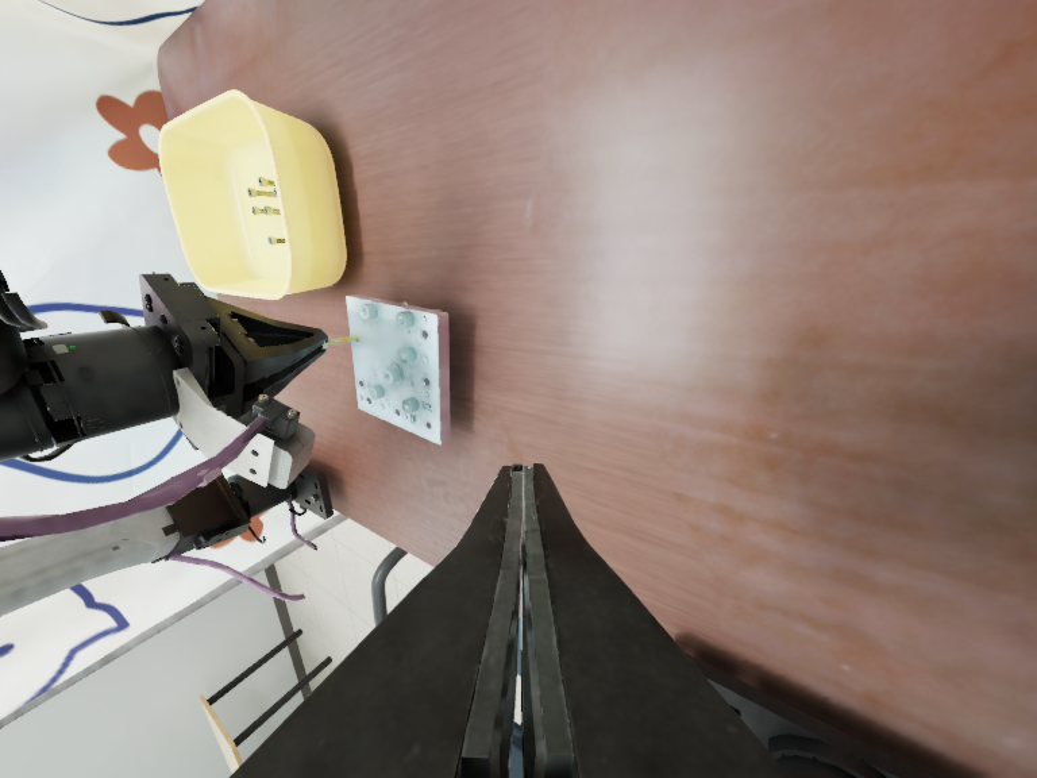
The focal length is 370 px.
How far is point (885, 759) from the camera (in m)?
0.197
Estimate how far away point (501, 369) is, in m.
0.300
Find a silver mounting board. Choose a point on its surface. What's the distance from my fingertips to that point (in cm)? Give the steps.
Where the fingertips would meet: pixel (523, 484), depth ≈ 9.8 cm
Silver mounting board: pixel (381, 345), depth ≈ 32.0 cm
Forward = object depth - fingertip depth = 32.0 - 9.8 = 22.2 cm
Right of the fingertips ≈ -11.9 cm
Down from the fingertips ≈ -6.2 cm
Straight-line distance = sqrt(forward^2 + right^2 + down^2) = sqrt(22.2^2 + (-11.9)^2 + (-6.2)^2) = 25.9 cm
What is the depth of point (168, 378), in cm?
21.4
